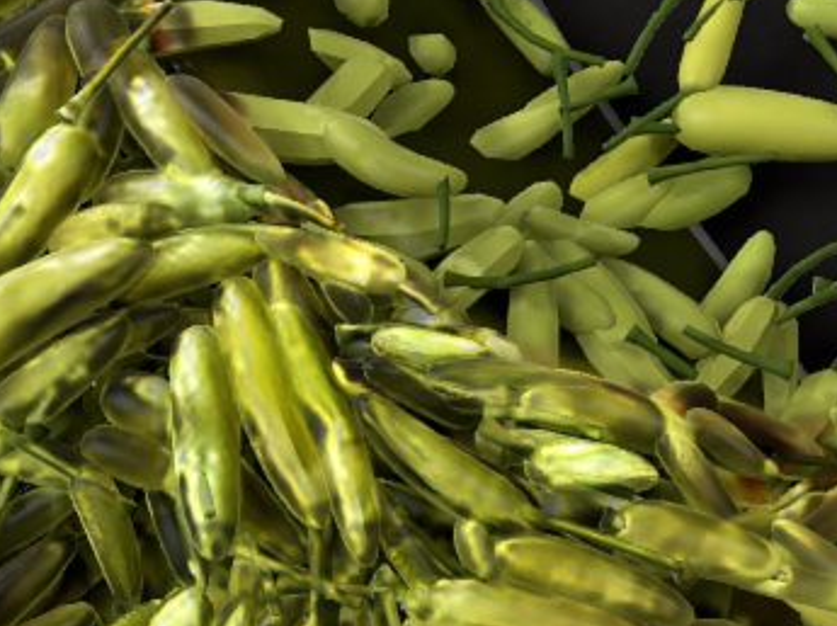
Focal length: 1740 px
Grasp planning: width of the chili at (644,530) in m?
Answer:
About 0.011 m
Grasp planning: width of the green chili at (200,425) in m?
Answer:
About 0.012 m
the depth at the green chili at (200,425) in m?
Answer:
About 0.304 m
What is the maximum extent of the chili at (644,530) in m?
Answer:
About 0.030 m
